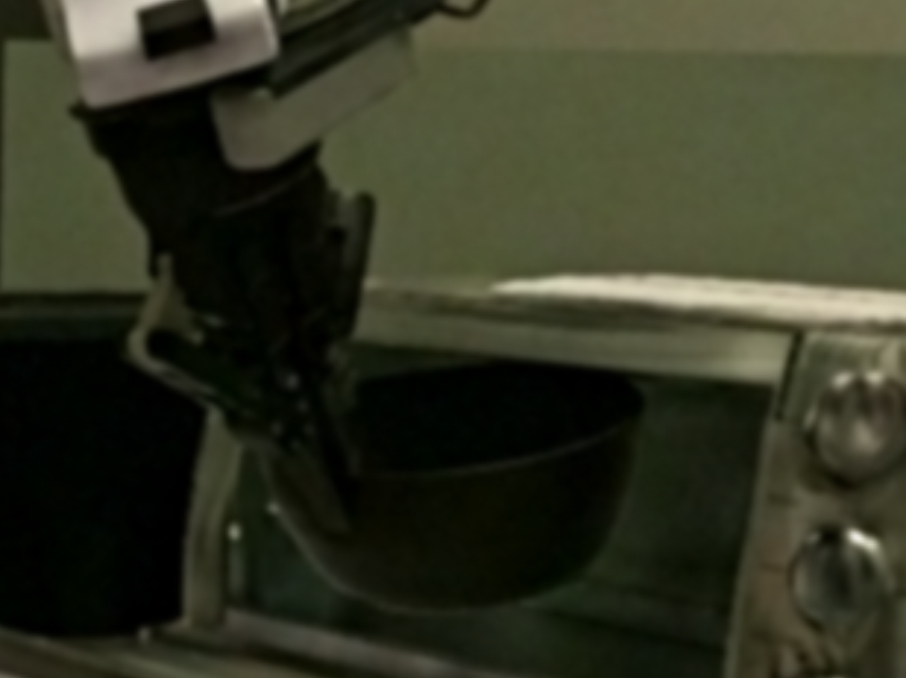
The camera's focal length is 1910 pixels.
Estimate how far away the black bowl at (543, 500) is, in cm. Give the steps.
Actual size ≈ 15.0 cm
Opposite edges: (272, 499), (635, 479)
Size in pixels = √((635 - 272)² + (499 - 479)²) = 364 px
Depth = focal length · actual size / size in pixels = 1910 · 15.0 / 364 = 78.7 cm
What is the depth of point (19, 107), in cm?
130.3
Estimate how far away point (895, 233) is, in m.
1.152
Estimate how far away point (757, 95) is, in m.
1.168
